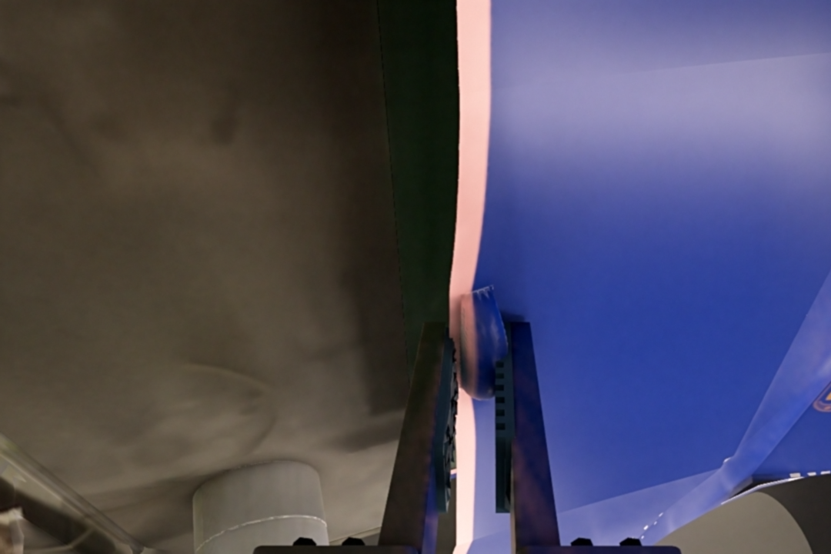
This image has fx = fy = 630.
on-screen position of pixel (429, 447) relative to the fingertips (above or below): below
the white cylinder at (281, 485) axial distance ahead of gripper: 8.7 in
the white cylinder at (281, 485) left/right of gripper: left
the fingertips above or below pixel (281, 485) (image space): above
